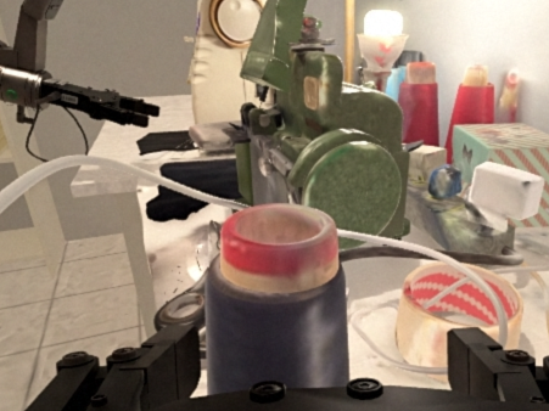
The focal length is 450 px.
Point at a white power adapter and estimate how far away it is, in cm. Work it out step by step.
Location: (485, 201)
Edge pixels: (492, 227), (512, 168)
Apparent size = √((512 - 492)² + (227 - 168)²) = 62 px
Physical size ≈ 6.2 cm
Depth = focal length · physical size / apparent size = 450 · 6.2 / 62 = 45.0 cm
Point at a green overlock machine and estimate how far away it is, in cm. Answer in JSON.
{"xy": [353, 178], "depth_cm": 37.8}
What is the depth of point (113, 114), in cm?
63.9
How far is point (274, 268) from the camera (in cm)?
13.9
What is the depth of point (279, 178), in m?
0.439
